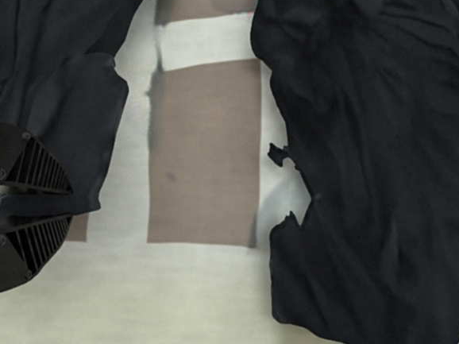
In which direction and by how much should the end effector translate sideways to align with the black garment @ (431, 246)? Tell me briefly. Just about 22.8 cm to the right.
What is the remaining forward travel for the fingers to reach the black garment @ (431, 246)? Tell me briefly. Looks like 8.6 cm.
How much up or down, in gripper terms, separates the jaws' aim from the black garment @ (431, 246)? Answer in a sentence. You need 3.0 cm down.
